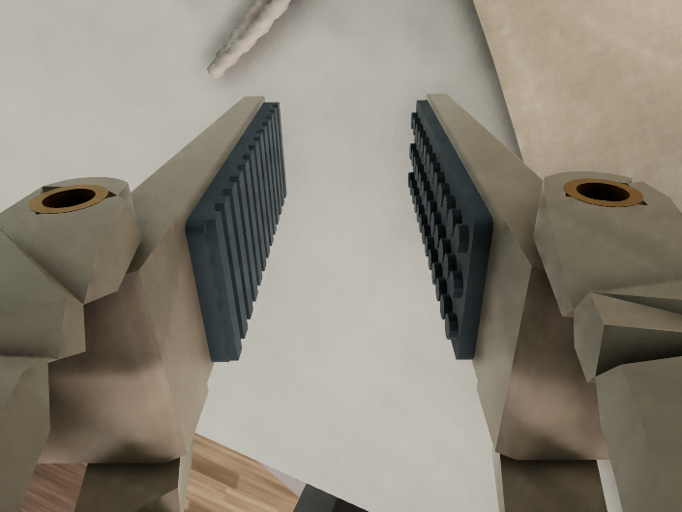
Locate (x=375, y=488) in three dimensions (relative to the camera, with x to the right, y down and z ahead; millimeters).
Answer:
(13, 90, 193)

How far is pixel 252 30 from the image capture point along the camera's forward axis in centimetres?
13.5

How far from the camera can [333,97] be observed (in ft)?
0.471

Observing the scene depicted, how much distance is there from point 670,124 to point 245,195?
0.356 ft

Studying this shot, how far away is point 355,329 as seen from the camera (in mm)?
170

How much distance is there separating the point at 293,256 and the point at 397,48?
0.070 m

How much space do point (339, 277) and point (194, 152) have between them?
0.099 m

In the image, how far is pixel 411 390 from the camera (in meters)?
0.172

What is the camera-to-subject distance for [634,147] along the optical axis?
123mm

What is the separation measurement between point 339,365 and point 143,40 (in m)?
0.121

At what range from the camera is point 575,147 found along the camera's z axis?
12.5 cm

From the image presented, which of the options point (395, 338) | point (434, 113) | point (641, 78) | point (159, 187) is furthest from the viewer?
point (395, 338)

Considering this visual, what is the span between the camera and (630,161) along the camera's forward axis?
12.4 cm

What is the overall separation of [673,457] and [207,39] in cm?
15.6

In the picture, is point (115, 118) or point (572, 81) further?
point (115, 118)

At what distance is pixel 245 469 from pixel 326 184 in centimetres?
137.9

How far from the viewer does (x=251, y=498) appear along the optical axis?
1.405 m

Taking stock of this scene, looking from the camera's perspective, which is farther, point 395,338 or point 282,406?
point 282,406

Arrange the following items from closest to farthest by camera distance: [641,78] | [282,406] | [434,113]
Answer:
1. [434,113]
2. [641,78]
3. [282,406]

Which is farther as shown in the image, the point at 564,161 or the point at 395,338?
the point at 395,338

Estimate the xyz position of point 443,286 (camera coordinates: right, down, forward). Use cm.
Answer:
(1.4, 0.4, 6.6)

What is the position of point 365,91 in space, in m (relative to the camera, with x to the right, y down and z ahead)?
(0.007, -0.046, 0.140)

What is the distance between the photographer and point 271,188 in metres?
0.087
